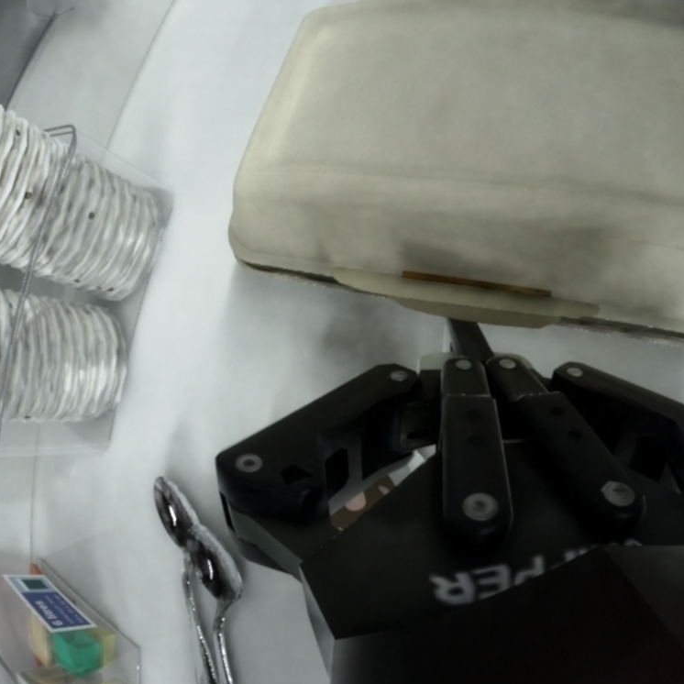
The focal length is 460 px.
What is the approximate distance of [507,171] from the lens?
128 mm

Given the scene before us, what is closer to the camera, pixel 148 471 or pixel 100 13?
pixel 148 471

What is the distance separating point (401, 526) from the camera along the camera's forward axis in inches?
3.04

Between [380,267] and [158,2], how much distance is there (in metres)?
0.429

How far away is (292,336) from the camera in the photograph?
248 millimetres

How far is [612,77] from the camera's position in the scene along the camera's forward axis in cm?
11.6

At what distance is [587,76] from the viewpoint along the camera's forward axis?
0.120 meters

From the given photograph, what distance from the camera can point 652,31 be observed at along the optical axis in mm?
113

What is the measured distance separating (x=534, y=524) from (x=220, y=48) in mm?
393

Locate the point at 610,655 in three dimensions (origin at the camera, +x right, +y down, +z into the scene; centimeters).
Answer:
(2.3, 2.9, 3.0)

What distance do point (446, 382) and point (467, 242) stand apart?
1.97 inches

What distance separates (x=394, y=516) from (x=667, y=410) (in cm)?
7.3

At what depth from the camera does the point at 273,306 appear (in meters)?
0.256

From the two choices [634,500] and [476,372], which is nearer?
[634,500]

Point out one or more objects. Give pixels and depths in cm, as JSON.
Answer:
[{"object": "metal spoon", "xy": [171, 508], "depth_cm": 26.2}, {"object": "beige takeout container", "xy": [568, 123], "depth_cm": 12.1}, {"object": "metal utensil", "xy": [220, 574], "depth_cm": 24.7}]

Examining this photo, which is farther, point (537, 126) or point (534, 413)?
point (537, 126)

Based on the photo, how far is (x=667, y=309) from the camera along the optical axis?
12.0cm

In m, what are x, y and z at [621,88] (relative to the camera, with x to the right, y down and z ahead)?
(0.091, -0.081, 0.115)
